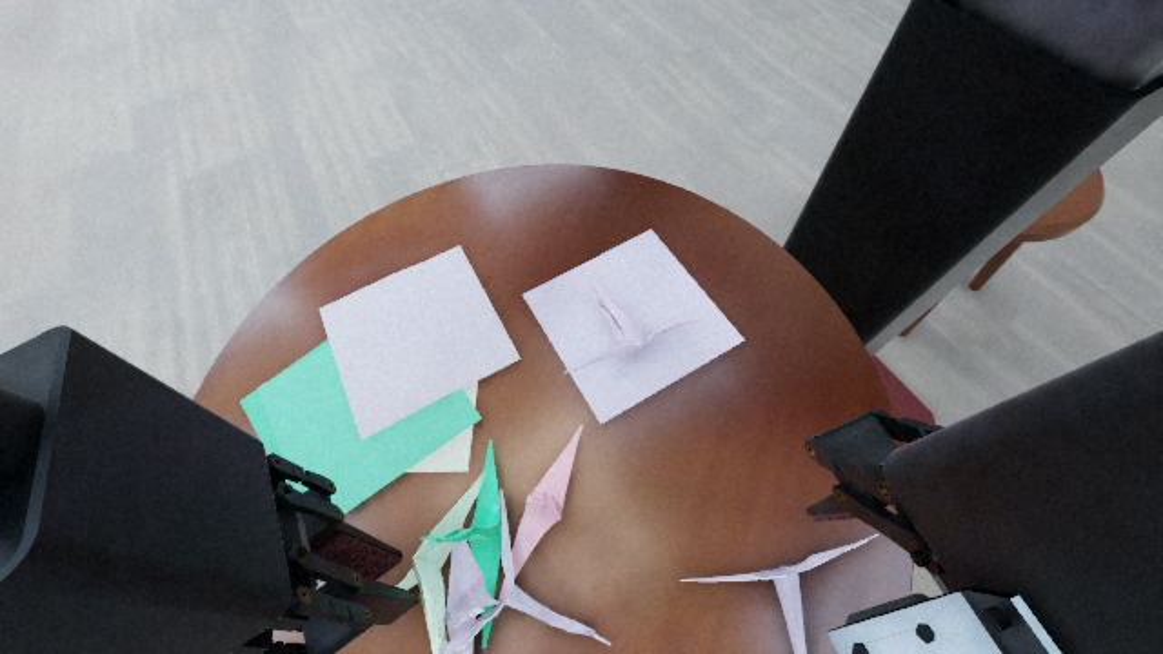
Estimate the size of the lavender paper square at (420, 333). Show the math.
Actual size ≈ 14.5 cm
Opposite edges: (339, 375), (488, 299)
Size in the image = √((488 - 339)² + (375 - 299)²) = 167 px
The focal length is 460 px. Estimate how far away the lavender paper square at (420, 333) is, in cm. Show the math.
Depth = focal length × actual size / size in the image = 460 × 14.5 / 167 = 39.9 cm
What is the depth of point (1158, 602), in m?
0.067
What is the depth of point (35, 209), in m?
1.397
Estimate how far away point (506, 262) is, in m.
0.458
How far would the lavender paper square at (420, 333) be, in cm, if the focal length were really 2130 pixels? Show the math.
Depth = focal length × actual size / size in the image = 2130 × 14.5 / 167 = 184.9 cm
